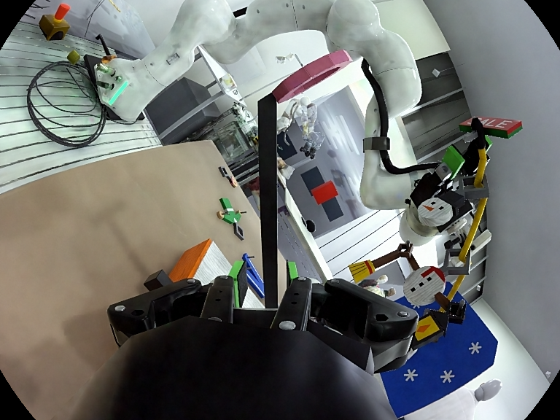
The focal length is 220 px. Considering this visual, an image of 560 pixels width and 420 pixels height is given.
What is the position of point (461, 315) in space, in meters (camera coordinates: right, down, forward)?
(0.159, 0.092, 0.133)

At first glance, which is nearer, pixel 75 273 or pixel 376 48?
pixel 75 273

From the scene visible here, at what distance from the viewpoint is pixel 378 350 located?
0.065 meters

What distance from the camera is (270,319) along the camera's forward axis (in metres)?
0.083

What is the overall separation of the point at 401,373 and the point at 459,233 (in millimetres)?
229

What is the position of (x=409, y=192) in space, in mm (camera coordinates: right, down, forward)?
(271, -36, 409)

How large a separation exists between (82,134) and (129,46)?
652 millimetres

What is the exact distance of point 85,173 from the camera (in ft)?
0.603

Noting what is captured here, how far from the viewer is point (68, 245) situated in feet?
0.450

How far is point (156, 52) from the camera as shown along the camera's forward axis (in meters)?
0.386

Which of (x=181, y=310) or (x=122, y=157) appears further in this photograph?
(x=122, y=157)

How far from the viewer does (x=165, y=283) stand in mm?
193

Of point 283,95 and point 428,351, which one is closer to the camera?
point 283,95

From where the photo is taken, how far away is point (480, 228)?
0.260m

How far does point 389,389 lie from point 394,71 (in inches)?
21.70

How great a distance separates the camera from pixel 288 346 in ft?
0.109

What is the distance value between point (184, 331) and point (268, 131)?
0.132m
